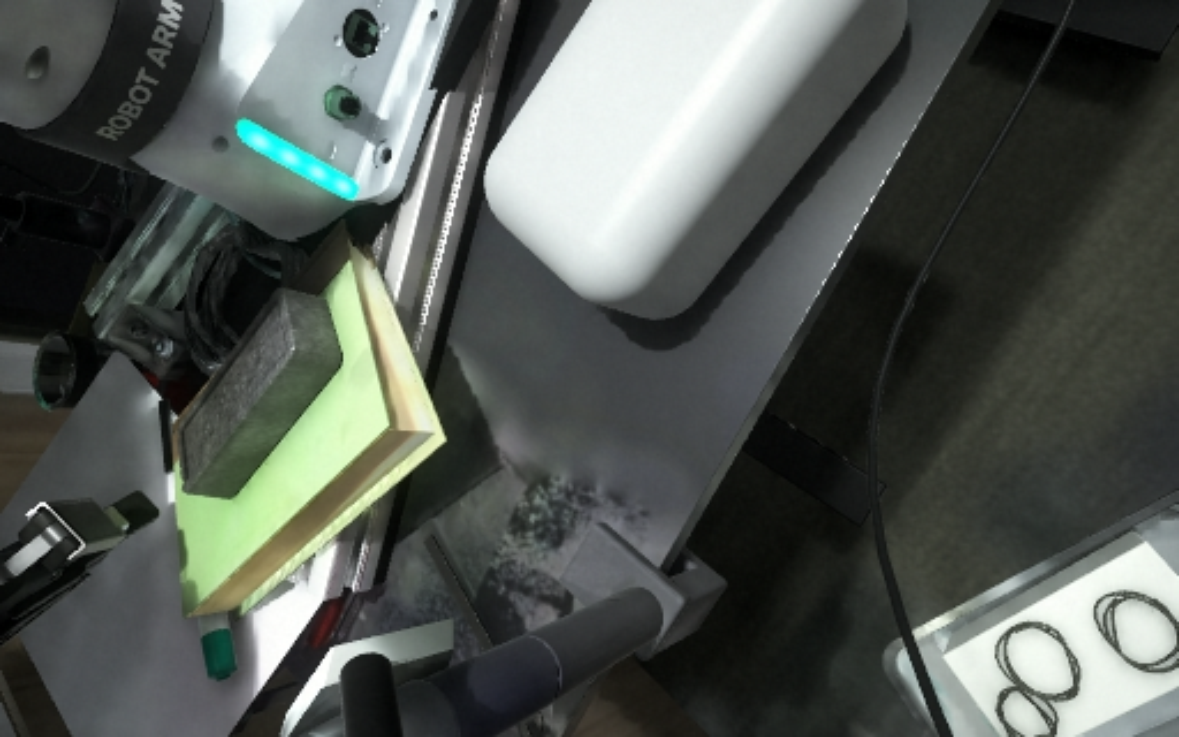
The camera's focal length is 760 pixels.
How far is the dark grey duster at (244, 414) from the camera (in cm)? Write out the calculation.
True size ≈ 13.3 cm
Edges: (187, 494), (326, 303)
Apparent size = sqrt((326 - 187)^2 + (494 - 303)^2) = 236 px
Distance from the camera = focal length * true size / apparent size = 760 * 13.3 / 236 = 42.8 cm
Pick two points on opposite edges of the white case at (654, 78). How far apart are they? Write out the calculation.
True size ≈ 11.5 cm
Edges: (580, 20), (788, 184)
Apparent size = sqrt((788 - 580)^2 + (184 - 20)^2) = 265 px
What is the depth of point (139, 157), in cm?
36.6
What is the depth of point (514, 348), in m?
0.444
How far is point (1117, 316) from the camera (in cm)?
101.0
